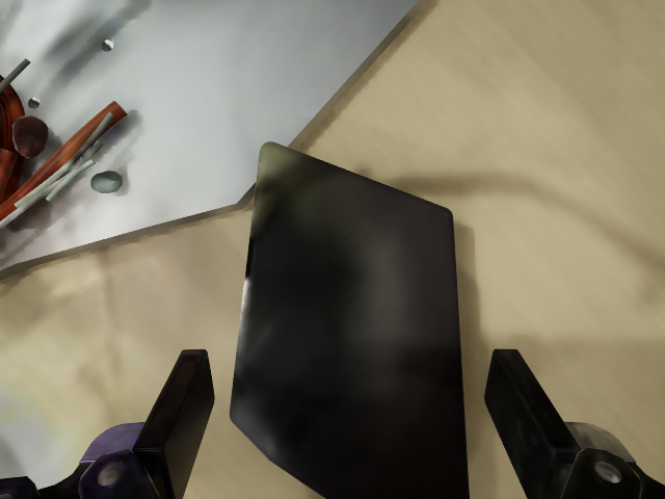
which nearer pixel [221, 480] or the black block near [325, 334]: black block near [325, 334]
camera-to-pixel [655, 232] distance (mm): 185
range offset pixel [16, 415] behind pixel [549, 424] (mm): 81
pixel [559, 335] depth estimate (mm): 182
pixel [241, 454] distance from lens (mm): 178
